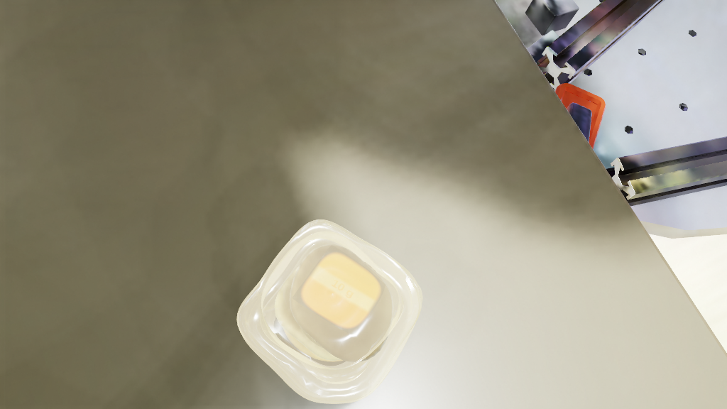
Q1. I want to know how far the surface at [713, 391] is from the clear plastic container at pixel [369, 306]. Use meters.
A1. 0.107

Q2. From this vantage point, how far off is the surface at [72, 297]? Use meters.
A2. 0.158

Q3. Which is farther away in this picture, the surface at [713, 391] or the clear plastic container at pixel [369, 306]?
A3. surface at [713, 391]

Q4. Please report the distance between the lens and the surface at [141, 83]. Use meters.
A4. 0.187

Q5. The surface at [715, 103]: how much farther than the surface at [353, 37]? Use meters.
A5. 0.133

Q6. Measure how far the surface at [271, 40] and the surface at [211, 159] are from each other. Use meters.
A6. 0.048

